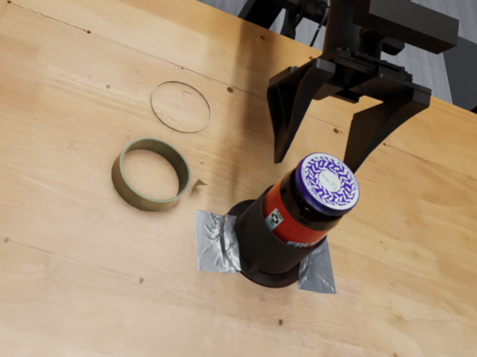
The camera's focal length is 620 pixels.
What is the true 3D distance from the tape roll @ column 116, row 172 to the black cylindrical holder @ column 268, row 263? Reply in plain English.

It's about 7.3in.

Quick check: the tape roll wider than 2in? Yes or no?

Yes.

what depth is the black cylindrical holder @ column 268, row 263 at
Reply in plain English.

It's 25.4in away.

